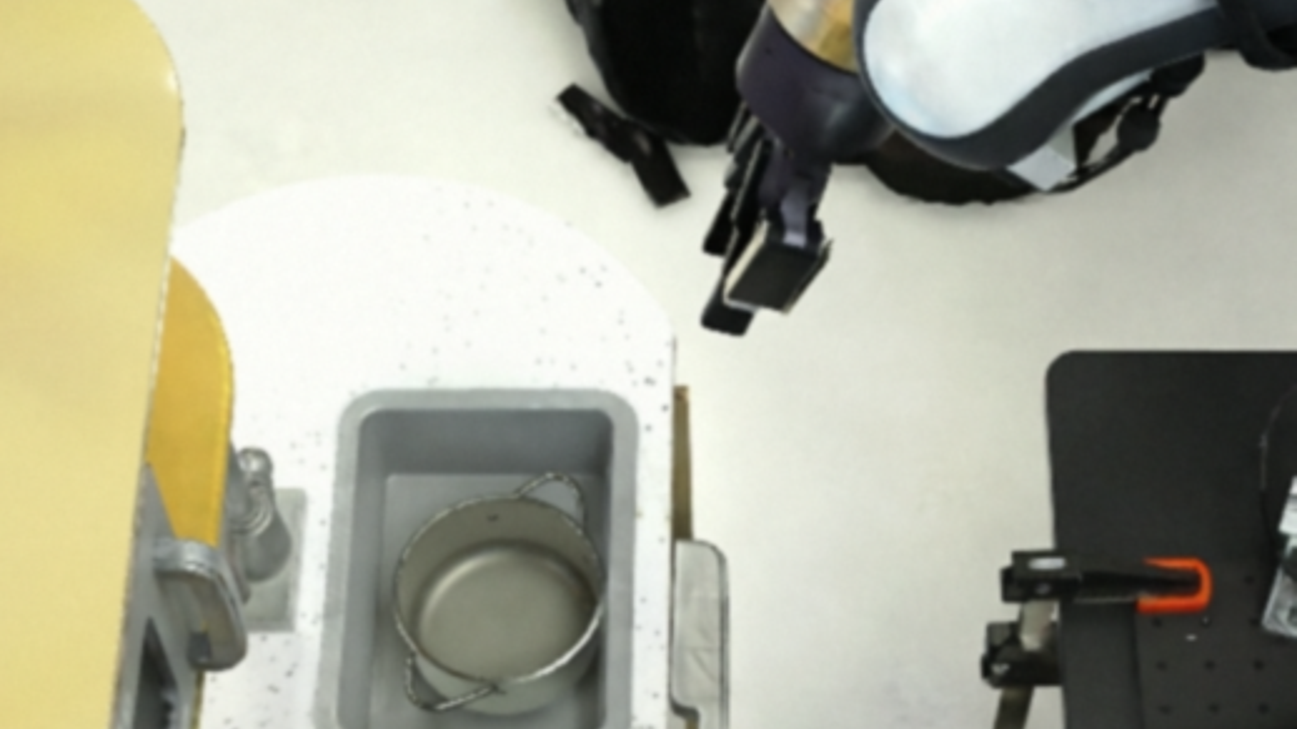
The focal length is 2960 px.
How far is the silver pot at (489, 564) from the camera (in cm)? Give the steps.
True span ≈ 13.5 cm
Edge pixels: (485, 496), (518, 713)
Apparent span = √((518 - 485)² + (713 - 496)²) = 219 px
Distance from the camera = focal length · true span / apparent span = 2960 · 13.5 / 219 = 182.5 cm
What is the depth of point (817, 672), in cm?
236.2
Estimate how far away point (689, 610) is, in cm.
190.9
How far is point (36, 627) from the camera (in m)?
1.310
